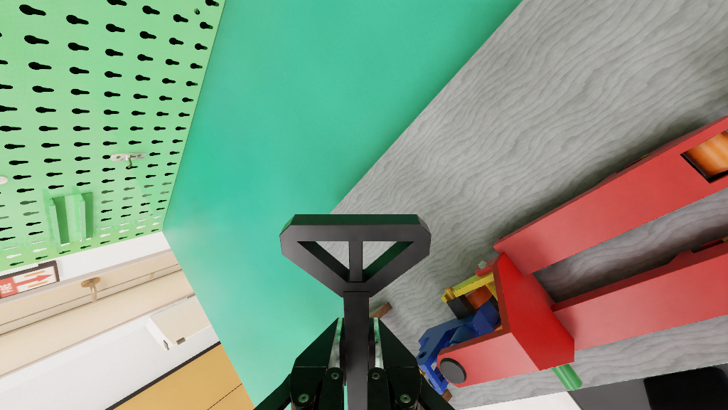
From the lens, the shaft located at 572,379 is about 22.9 cm away.
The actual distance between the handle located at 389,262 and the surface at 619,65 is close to 23.3 cm.
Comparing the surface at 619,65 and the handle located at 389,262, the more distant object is the surface at 619,65.
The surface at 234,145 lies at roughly 67.9 cm from the camera.
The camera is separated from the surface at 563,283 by 25.8 cm.
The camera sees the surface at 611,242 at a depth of 23.1 cm.
